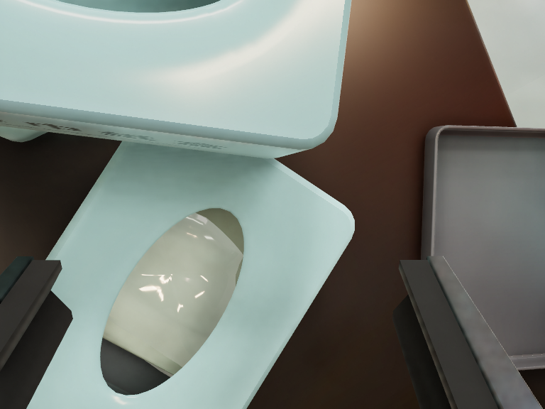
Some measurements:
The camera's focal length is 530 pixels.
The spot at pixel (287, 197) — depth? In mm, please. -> 233
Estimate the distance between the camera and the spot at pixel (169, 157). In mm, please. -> 221
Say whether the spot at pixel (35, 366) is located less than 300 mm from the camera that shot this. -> yes
